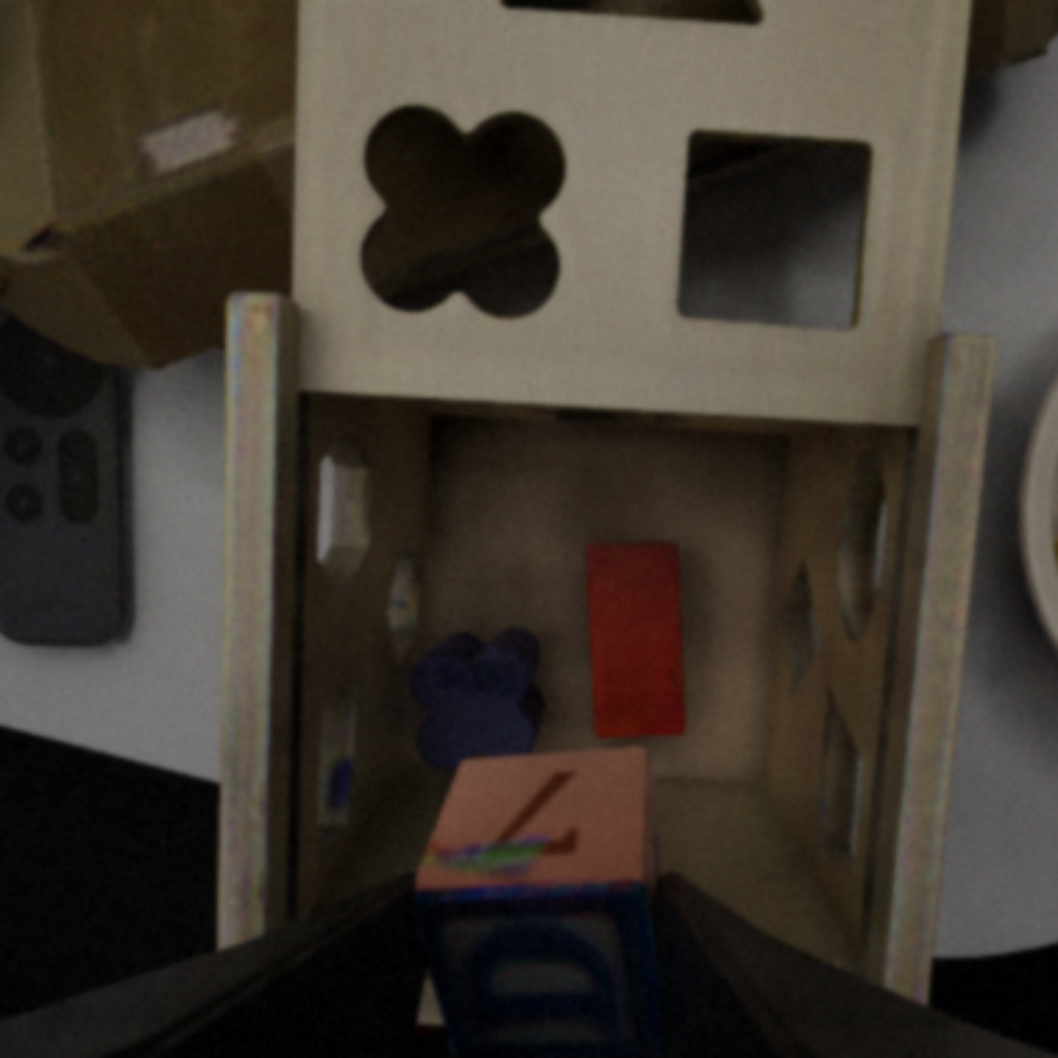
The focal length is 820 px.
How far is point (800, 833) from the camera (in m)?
0.229
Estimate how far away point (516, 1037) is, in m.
0.106
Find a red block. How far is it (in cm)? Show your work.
Location: (647, 619)
Edge pixels: (631, 540), (640, 735)
Apparent size = sqrt((640 - 631)^2 + (735 - 540)^2) = 195 px
Actual size: about 6.0 cm
Distance from the camera = focal length * actual size / apparent size = 820 * 6.0 / 195 = 25.2 cm
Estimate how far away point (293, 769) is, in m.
0.172
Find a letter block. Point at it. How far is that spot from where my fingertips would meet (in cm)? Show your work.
Where the fingertips would meet: pixel (534, 901), depth: about 10.9 cm
Letter block: pixel (583, 975), depth: about 10.1 cm
Ahead = object depth - fingertip depth = 10.1 - 10.9 = -0.8 cm
Right of the fingertips: about 0.6 cm
Down from the fingertips: about 0.6 cm
Total distance = sqrt(ahead^2 + right^2 + down^2) = sqrt((-0.8)^2 + 0.6^2 + 0.6^2) = 1.2 cm
